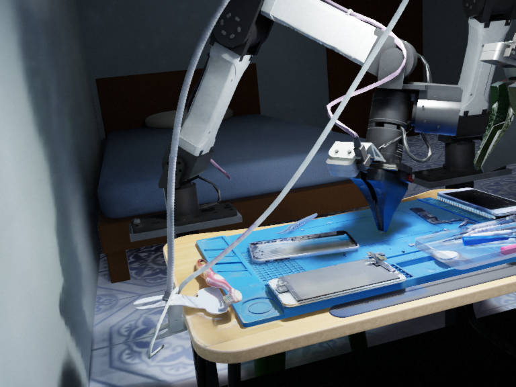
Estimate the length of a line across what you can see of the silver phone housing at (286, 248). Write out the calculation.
Actual size ≈ 15.9 cm
Endpoints: (250, 253), (354, 239)
Apparent size = √((354 − 250)² + (253 − 239)²) = 105 px
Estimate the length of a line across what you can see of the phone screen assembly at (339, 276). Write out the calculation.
Actual size ≈ 15.2 cm
Endpoints: (273, 292), (390, 265)
Apparent size = √((390 − 273)² + (292 − 265)²) = 120 px
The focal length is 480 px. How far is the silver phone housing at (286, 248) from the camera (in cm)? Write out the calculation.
Distance from the camera = focal length × actual size / apparent size = 480 × 15.9 / 105 = 72.7 cm
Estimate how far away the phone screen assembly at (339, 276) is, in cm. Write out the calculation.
Distance from the camera = focal length × actual size / apparent size = 480 × 15.2 / 120 = 60.8 cm
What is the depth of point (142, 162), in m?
2.082
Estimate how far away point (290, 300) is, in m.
0.545
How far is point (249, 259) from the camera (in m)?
0.711
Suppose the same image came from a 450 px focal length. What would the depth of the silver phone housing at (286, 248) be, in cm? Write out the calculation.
Distance from the camera = focal length × actual size / apparent size = 450 × 15.9 / 105 = 68.1 cm
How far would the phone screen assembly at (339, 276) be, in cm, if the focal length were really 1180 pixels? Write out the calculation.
Distance from the camera = focal length × actual size / apparent size = 1180 × 15.2 / 120 = 149.5 cm
